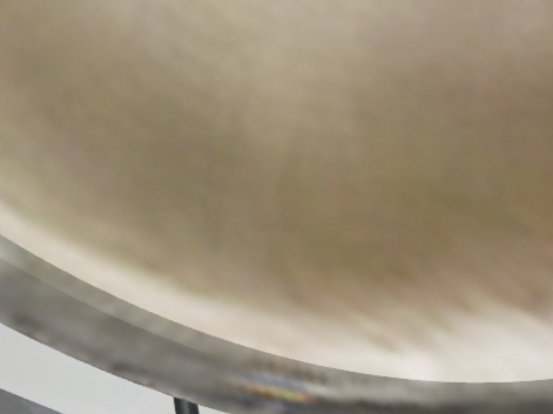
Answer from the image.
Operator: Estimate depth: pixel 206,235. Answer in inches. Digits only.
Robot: 3.2
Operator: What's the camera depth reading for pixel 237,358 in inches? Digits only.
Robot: 2.9
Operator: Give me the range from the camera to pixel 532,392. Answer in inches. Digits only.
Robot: 3.0
